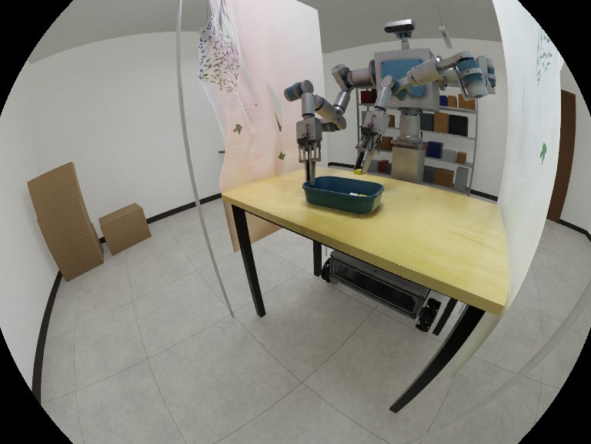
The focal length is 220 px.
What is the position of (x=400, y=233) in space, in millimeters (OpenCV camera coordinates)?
(250, 27, 473)

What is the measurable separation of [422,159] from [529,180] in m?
0.65

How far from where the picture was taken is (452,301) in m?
0.78

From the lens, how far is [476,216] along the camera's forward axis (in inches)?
20.19

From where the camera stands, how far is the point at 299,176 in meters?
1.02

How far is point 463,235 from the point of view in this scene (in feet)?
1.41

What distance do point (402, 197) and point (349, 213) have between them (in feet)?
0.81

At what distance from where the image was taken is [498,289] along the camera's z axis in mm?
256

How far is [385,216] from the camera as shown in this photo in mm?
562

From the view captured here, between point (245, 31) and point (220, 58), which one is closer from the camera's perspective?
point (220, 58)

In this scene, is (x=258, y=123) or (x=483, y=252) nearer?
(x=483, y=252)

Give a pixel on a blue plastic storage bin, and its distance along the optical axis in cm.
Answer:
(329, 188), 76.0 cm

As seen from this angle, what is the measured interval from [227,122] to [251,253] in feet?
1.93

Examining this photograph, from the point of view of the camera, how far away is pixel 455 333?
1.111 feet

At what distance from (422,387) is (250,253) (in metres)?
0.88

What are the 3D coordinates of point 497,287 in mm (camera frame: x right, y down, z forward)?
(370, 120, 259)

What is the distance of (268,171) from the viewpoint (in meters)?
1.02

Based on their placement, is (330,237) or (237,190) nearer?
(330,237)
